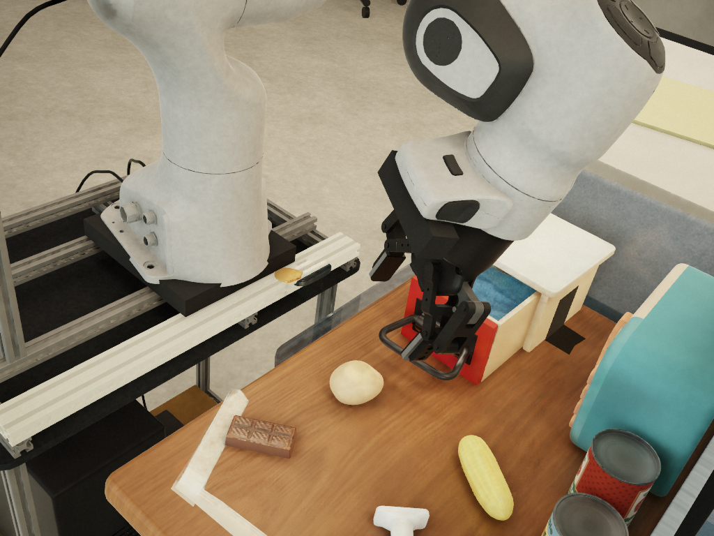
Between the white drawer cabinet @ (558, 259) and the potato @ (351, 386), what's closest to the camera?
The closer one is the potato.

Between point (173, 375) and the brown chocolate bar @ (270, 442), what's closest to the camera?
The closer one is the brown chocolate bar @ (270, 442).

Between point (629, 213) and point (360, 451), what's closest to the camera?
The closer one is point (360, 451).

Between the yellow corn @ (501, 505) and point (342, 220), what's closest to the camera?
The closer one is the yellow corn @ (501, 505).

Between point (201, 19) and point (32, 266), what's closest to the camera?
The closer one is point (201, 19).

the depth at point (19, 283)? (in millimeters)
Roughly 867 mm.

need distance the brown chocolate bar @ (270, 442) to the potato @ (351, 386)
(in millimeters)
Looks like 100 mm.

Could you work out the distance between the yellow corn @ (501, 505) and point (360, 451)? (in millimeters)
145 mm

